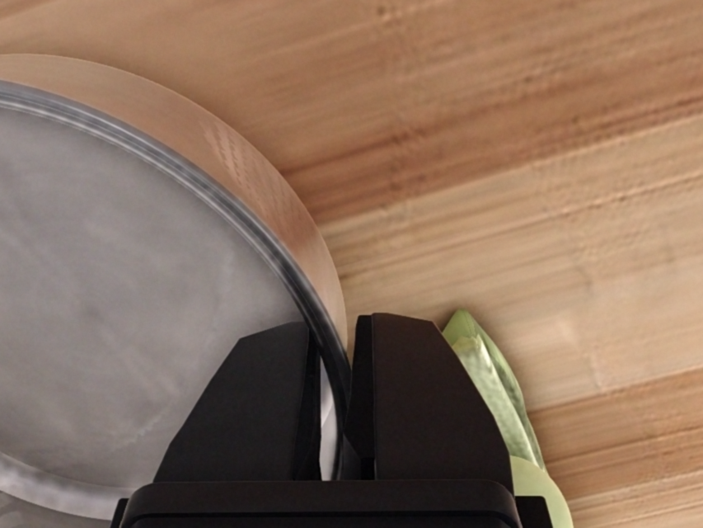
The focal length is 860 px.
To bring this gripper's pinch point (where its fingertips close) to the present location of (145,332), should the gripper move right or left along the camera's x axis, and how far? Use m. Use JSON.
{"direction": "left", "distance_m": 0.033}

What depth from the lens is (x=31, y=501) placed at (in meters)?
0.16

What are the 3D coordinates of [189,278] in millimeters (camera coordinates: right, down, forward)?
(-27, 2, 141)

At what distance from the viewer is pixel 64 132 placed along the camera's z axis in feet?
0.43

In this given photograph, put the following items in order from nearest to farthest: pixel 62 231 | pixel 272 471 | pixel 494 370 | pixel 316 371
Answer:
pixel 272 471 < pixel 316 371 < pixel 62 231 < pixel 494 370

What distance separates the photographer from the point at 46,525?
0.16 metres

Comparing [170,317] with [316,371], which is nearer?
[316,371]

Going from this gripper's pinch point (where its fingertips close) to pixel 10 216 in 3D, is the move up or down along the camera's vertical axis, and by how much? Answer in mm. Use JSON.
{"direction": "up", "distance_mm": 24}

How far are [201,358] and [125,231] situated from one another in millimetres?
26

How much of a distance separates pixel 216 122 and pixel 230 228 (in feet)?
0.07

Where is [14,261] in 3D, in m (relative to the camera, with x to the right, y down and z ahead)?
(-0.056, 0.000, 0.143)

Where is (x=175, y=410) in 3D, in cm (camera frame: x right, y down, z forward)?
(-3.2, 2.6, 15.5)

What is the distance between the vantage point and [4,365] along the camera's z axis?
0.506ft

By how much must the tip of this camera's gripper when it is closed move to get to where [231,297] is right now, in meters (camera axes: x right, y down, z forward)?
(-0.018, -0.011, 0.010)

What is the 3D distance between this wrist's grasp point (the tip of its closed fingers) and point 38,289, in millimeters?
54

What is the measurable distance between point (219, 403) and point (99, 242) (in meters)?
0.05

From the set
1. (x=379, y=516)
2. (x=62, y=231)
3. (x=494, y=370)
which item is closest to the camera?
(x=379, y=516)

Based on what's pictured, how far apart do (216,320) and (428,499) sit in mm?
91

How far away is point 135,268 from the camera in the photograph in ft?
0.46

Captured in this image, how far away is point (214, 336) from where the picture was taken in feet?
0.48

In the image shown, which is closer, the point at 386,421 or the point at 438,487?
the point at 438,487

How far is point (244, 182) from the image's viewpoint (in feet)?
0.38

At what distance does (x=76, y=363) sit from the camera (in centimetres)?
15.3

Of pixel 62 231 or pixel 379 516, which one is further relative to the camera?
pixel 62 231

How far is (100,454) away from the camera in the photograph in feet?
0.53
